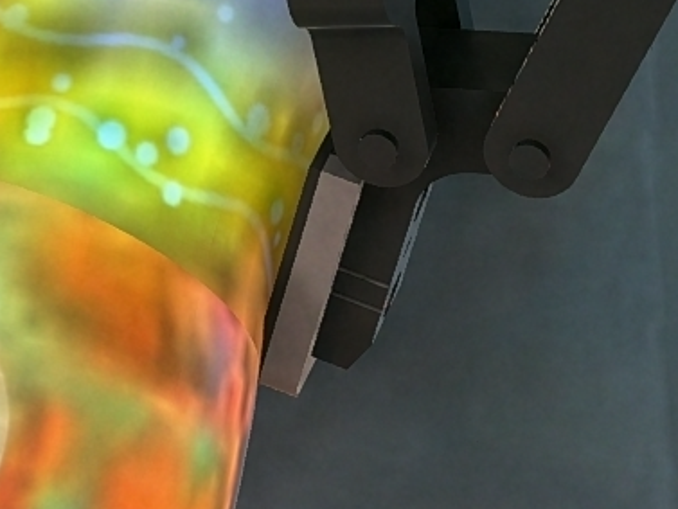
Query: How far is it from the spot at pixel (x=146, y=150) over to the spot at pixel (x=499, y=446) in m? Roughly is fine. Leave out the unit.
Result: 0.09
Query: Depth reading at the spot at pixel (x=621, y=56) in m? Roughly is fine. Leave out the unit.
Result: 0.51
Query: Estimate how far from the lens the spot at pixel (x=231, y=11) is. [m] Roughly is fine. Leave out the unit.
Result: 0.54
